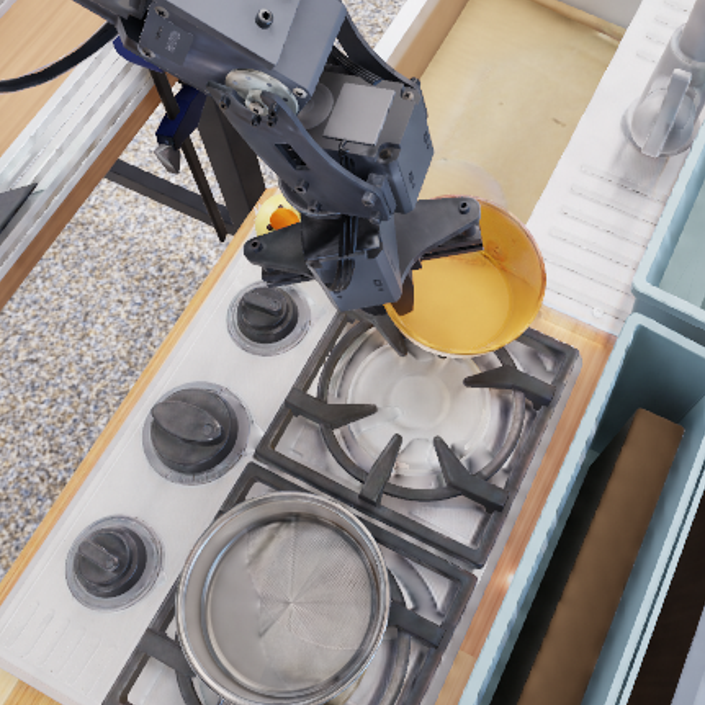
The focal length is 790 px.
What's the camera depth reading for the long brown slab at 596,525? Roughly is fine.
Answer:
Roughly 0.29 meters from the viewpoint.
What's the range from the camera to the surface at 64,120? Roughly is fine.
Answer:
The surface at 64,120 sits about 0.53 meters away.
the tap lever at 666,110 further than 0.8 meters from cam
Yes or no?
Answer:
No.
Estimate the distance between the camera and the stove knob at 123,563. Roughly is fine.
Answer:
The stove knob at 123,563 sits about 0.40 meters away.
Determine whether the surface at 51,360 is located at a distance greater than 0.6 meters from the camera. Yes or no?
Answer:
Yes.
